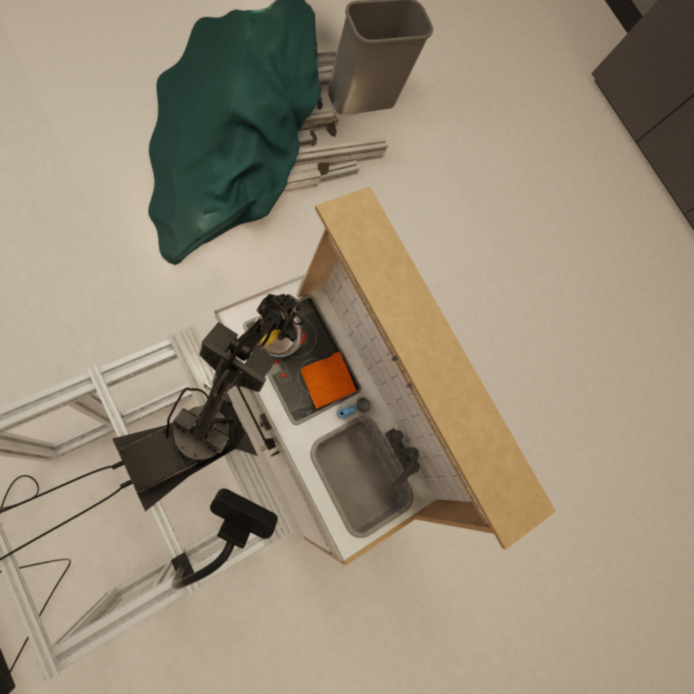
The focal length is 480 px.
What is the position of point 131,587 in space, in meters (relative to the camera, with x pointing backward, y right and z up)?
(-1.369, -0.619, -0.691)

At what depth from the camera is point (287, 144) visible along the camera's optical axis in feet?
5.895

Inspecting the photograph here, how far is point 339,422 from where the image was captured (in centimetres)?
113.7

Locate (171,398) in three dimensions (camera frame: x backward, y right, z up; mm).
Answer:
(-1534, -565, -165)

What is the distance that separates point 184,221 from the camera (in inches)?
63.32

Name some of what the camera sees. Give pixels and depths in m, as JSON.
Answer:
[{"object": "orange cloth", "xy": [329, 372], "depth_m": 1.154}, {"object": "green sheet", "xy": [194, 155], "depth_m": 1.677}]

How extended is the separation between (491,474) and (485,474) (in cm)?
1.1

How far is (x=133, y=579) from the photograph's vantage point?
136.5 cm

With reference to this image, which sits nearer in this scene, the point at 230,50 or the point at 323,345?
the point at 323,345

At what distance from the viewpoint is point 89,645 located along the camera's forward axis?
0.874 metres

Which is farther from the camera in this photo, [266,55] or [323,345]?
[266,55]

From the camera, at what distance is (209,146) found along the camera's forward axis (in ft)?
5.586

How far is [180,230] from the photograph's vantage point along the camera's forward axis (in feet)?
5.238

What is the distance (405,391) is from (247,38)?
1.730 m

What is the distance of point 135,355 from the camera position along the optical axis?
1031mm

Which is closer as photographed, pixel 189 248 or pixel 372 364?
pixel 372 364

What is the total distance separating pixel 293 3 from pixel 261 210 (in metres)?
1.116

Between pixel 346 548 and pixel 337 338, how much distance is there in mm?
490
